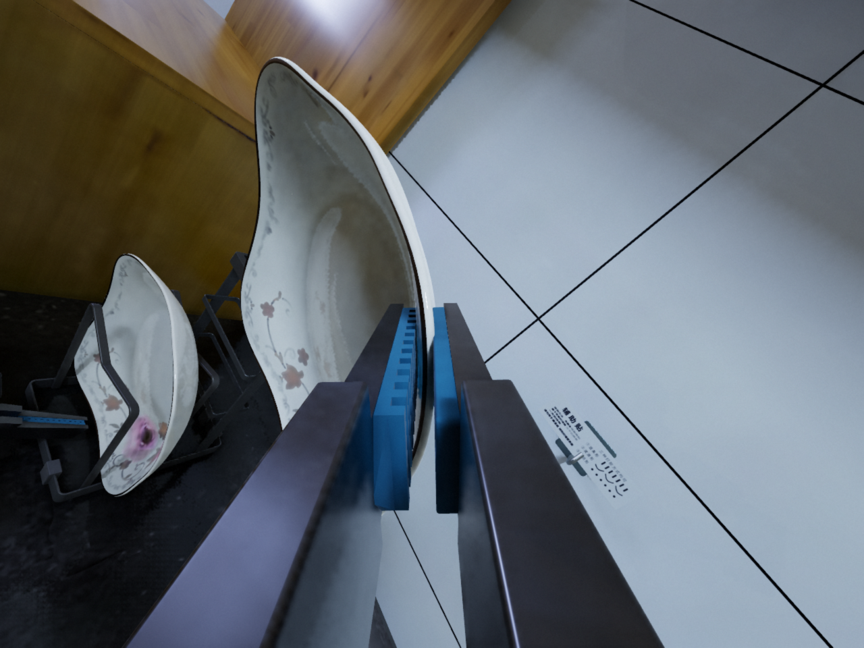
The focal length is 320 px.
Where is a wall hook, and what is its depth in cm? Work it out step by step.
Location: (582, 446)
Endpoints: (573, 466), (604, 440)
Apparent span = sqrt((604 - 573)^2 + (466 - 440)^2) = 40 px
Actual span ≈ 4.1 cm
Distance from the camera = focal length * actual span / apparent span = 320 * 4.1 / 40 = 32.8 cm
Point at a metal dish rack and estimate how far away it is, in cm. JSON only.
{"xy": [212, 306], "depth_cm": 36.6}
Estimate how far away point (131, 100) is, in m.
0.296
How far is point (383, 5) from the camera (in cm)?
49.7
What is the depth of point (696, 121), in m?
0.307
